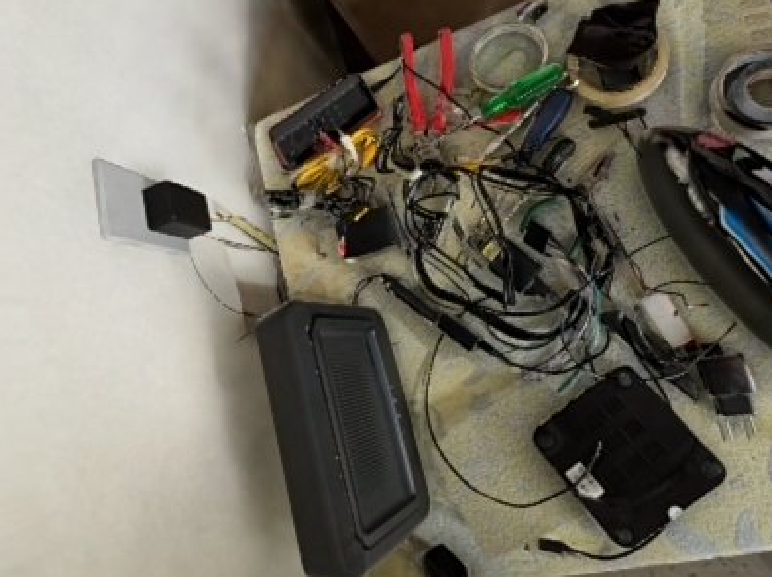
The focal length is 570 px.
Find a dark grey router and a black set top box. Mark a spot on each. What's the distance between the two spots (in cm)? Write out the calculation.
Dark grey router: at (362, 436), depth: about 55.5 cm
Black set top box: at (680, 468), depth: about 53.2 cm
Gap in the image plane: about 29.9 cm
Depth gap = 55.5 - 53.2 = 2.3 cm
Straight-line distance = sqrt(gap in the image plane^2 + depth gap^2) = sqrt(29.9^2 + 2.3^2) = 30.0 cm
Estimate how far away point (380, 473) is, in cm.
56.0
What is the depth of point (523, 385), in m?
0.626
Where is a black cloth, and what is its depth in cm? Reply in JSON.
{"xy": [613, 46], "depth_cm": 63.4}
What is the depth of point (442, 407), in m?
0.655
